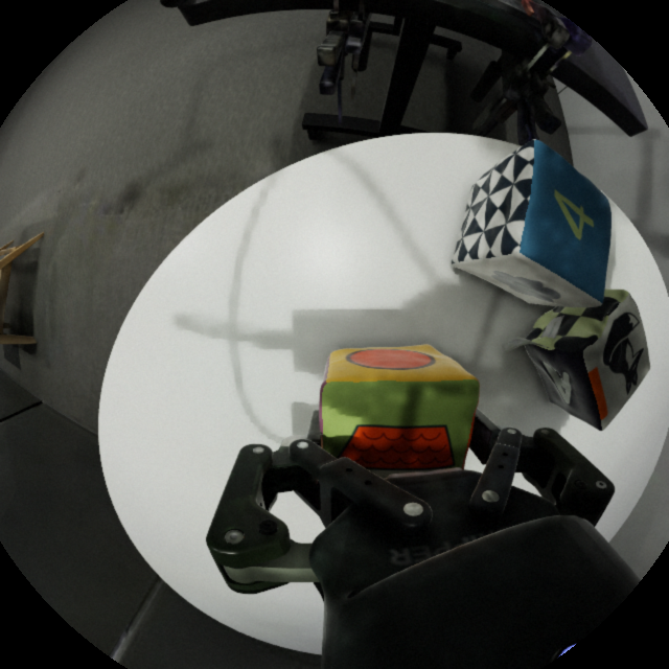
Looking through the camera, the patterned toy cube at [566, 248] is about 9.9 cm away.
In camera coordinates, the spot at [217, 411] has a depth of 20.6 cm.
Seen from the camera, the spot at [521, 189] lies at a depth of 10.2 cm.
From the lens, the spot at [503, 120] is about 24.3 cm away.
Between the spot at [180, 213] and the spot at [343, 281], the one lying at greater depth is the spot at [180, 213].
The distance from the camera to the spot at [442, 505] is 7.0 cm.
The camera's distance to the spot at [339, 264] comes out to 18.5 cm.
Between the patterned toy cube at [566, 248] and the spot at [521, 189], the distance is 3.8 cm.
